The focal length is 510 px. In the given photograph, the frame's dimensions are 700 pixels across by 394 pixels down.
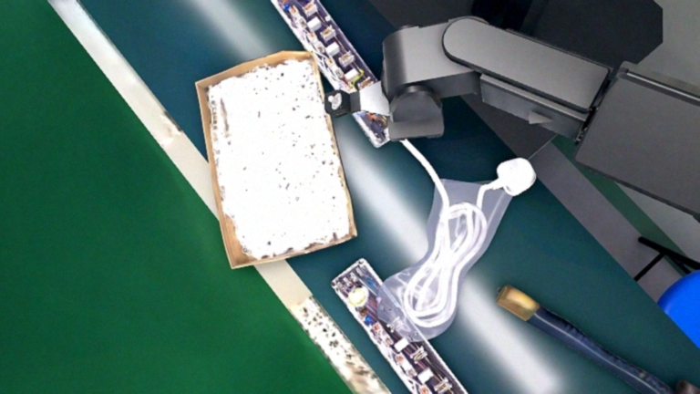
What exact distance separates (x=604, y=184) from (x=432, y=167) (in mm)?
904

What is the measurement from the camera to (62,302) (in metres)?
0.788

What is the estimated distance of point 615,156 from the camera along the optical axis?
1.367ft

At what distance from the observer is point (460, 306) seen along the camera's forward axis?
717 millimetres

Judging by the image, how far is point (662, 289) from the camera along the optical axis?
1373 mm

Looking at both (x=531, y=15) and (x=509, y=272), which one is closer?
(x=509, y=272)

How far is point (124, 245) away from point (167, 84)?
26.6cm

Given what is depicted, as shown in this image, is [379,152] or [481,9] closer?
[379,152]

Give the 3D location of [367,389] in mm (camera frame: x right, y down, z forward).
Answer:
(25, 271, 714)

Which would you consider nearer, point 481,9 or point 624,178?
point 624,178

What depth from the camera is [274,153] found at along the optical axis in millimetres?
754

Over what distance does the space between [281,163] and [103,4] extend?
1.409ft

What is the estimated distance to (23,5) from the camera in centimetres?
87.8

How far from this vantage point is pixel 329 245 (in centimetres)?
71.6

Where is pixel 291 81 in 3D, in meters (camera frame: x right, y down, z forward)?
(-0.090, -0.176, 0.774)

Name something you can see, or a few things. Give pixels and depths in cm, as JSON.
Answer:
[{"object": "shallow open-top box", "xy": [211, 156], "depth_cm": 75.9}, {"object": "hammer", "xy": [533, 309], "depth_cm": 68.2}, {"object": "power strip", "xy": [424, 359], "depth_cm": 69.6}, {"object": "white cord", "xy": [417, 156], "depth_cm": 73.4}, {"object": "white cable coil", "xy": [454, 233], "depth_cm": 70.9}]

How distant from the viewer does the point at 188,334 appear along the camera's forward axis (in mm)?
758

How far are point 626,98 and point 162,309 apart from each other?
671 millimetres
